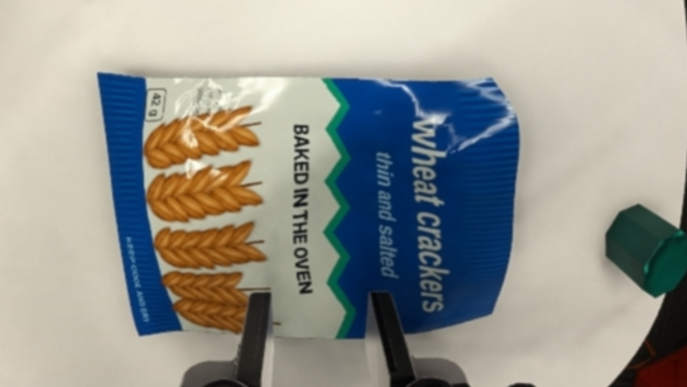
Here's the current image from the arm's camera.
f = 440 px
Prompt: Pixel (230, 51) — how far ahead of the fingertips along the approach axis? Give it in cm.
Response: 8.6

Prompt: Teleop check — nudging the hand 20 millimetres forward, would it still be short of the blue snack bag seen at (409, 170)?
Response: Yes.

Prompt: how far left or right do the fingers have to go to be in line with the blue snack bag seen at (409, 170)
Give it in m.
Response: right 0.032

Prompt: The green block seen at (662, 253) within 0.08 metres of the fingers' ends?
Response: No.

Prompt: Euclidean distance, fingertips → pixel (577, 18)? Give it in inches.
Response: 7.1

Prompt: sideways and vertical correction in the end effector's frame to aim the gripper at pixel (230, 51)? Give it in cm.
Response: left 3.7, up 7.3

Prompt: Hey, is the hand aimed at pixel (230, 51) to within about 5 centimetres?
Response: No.

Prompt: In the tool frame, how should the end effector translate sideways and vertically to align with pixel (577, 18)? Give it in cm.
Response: right 12.5, up 9.9

